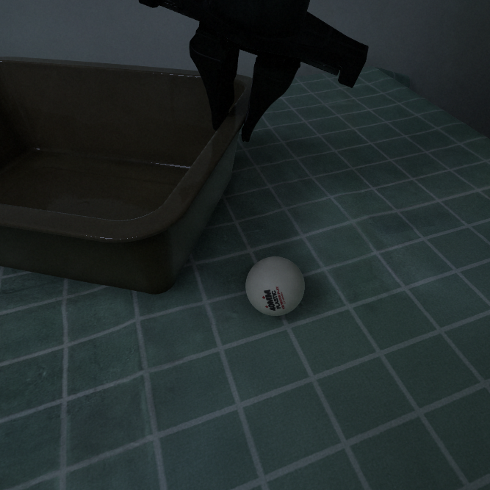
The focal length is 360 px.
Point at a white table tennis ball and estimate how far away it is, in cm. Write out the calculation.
Location: (280, 276)
Edges: (245, 286), (304, 286)
Span in the image = 304 − 245 = 59 px
Actual span ≈ 3.9 cm
Distance = focal length × actual span ÷ span in the image = 360 × 3.9 ÷ 59 = 23.8 cm
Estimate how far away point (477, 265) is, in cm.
28.5
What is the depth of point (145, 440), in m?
0.20
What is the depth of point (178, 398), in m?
0.21
